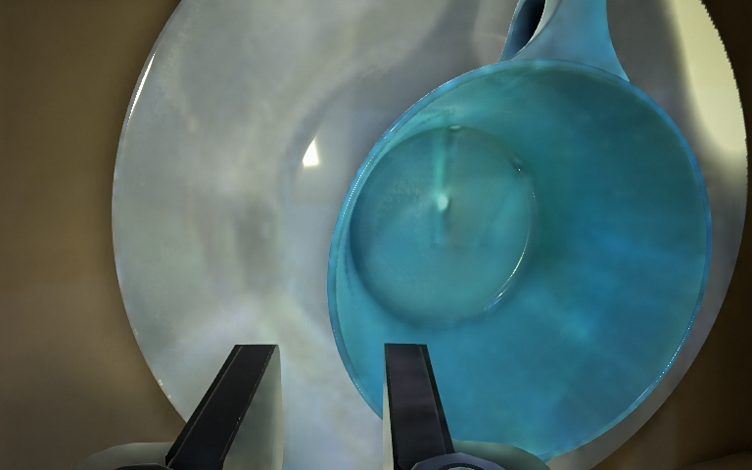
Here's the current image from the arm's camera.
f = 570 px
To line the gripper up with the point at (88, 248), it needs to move 83 millimeters to the left.
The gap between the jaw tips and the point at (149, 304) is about 88 millimeters.
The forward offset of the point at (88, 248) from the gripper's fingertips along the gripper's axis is 84 millimeters.
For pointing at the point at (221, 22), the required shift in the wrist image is up.
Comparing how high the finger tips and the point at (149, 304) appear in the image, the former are lower.
